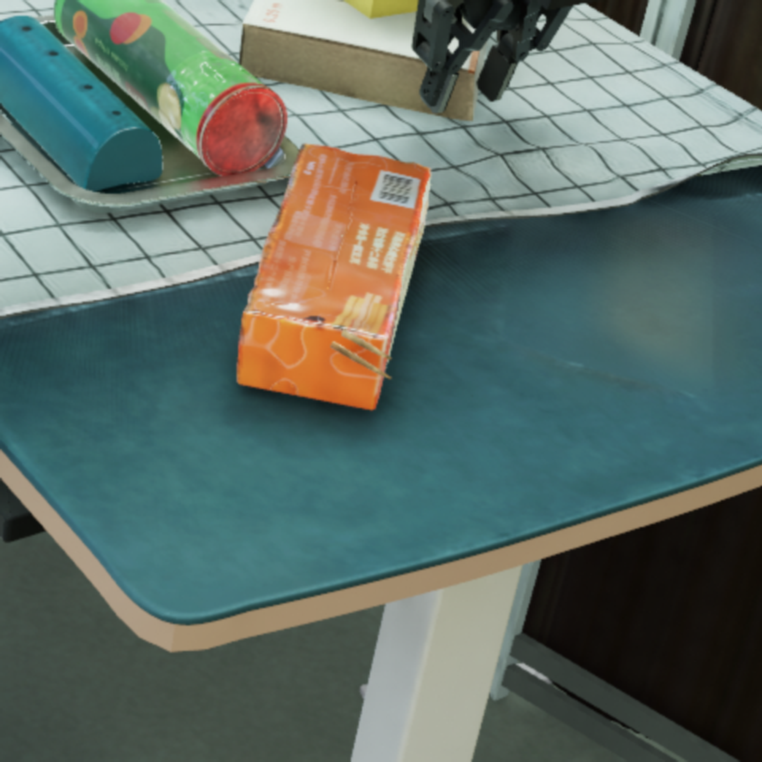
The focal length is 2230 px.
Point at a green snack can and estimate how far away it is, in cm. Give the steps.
Pixel: (123, 45)
Edges: (119, 87), (180, 15)
Apparent span = √((180 − 119)² + (87 − 15)²) = 94 px
Physical span ≈ 6.5 cm
Distance = focal length × physical span ÷ apparent span = 2230 × 6.5 ÷ 94 = 154.2 cm
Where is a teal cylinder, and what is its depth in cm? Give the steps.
Pixel: (80, 100)
Edges: (36, 141), (98, 79)
Apparent span = √((98 − 36)² + (141 − 79)²) = 88 px
Physical span ≈ 5.8 cm
Distance = focal length × physical span ÷ apparent span = 2230 × 5.8 ÷ 88 = 147.0 cm
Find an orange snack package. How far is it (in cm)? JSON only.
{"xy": [308, 337], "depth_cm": 126.7}
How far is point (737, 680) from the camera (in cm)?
207.0
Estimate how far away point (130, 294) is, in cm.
135.2
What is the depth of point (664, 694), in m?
2.131
